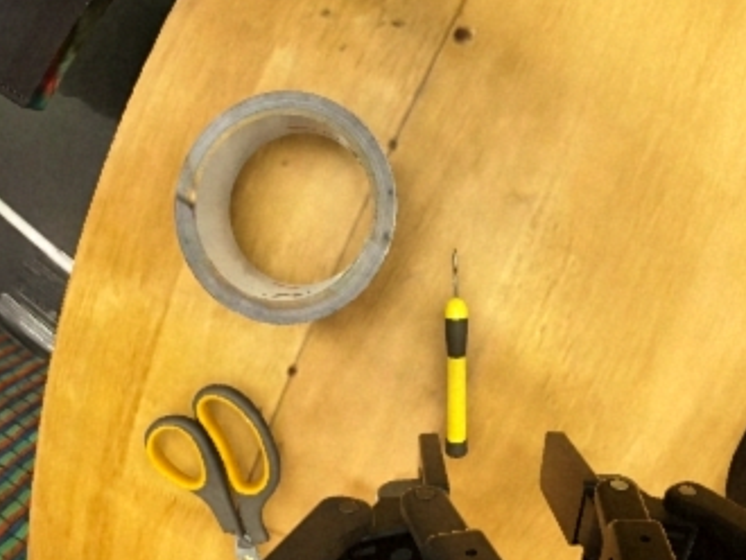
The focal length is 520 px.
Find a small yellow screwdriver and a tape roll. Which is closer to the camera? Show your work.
Small yellow screwdriver: pixel (460, 310), depth ≈ 24.9 cm
Tape roll: pixel (193, 188), depth ≈ 19.8 cm
Compare the depths: 19.8 < 24.9
Closer: tape roll
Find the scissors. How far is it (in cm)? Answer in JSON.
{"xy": [215, 486], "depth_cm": 27.8}
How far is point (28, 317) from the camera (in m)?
1.029
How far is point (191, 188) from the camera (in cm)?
19.8
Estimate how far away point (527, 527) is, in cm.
29.5
